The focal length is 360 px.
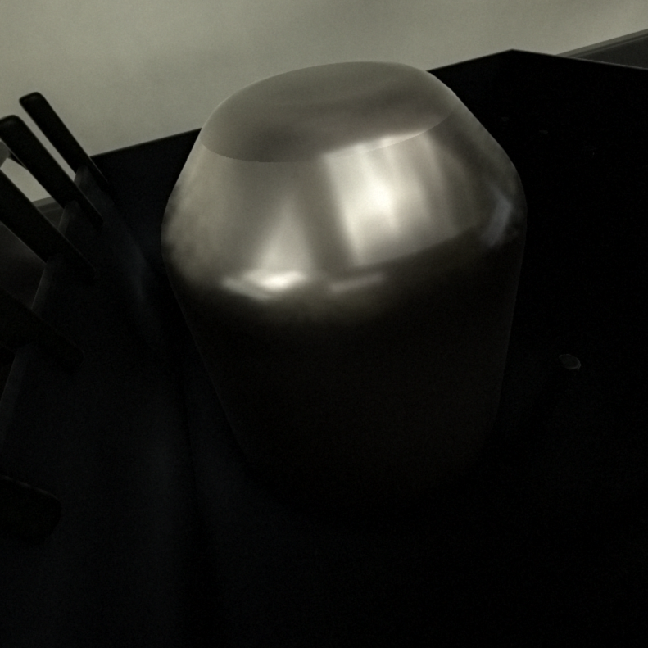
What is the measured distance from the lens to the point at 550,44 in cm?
29.1

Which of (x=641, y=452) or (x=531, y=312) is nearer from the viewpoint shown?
(x=641, y=452)

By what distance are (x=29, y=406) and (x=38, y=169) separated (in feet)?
0.339

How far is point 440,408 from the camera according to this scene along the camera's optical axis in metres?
0.110

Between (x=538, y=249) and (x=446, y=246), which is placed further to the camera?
(x=538, y=249)

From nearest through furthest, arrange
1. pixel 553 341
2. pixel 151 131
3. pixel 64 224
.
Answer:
pixel 64 224 < pixel 553 341 < pixel 151 131

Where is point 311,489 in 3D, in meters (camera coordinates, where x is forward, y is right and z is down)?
(0.142, -0.004, 0.061)

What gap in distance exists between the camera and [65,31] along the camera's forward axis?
0.178m

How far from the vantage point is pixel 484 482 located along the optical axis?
155mm

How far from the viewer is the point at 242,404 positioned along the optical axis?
4.71 inches

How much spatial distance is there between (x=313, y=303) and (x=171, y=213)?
0.054 metres

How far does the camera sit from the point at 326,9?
0.213 m

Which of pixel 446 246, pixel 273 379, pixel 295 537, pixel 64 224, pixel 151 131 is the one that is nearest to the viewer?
pixel 446 246

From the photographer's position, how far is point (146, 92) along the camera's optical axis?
0.684 ft

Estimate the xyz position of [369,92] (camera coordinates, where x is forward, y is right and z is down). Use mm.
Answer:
(81, 11, -56)

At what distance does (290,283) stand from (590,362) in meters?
0.179

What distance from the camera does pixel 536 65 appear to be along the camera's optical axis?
0.212 m

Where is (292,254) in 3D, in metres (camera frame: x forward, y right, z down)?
(0.078, -0.007, -0.016)

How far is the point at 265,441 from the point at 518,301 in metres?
0.172

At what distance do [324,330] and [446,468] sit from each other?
0.089 meters

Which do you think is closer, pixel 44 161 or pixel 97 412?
pixel 97 412

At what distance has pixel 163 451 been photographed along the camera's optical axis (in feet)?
0.486
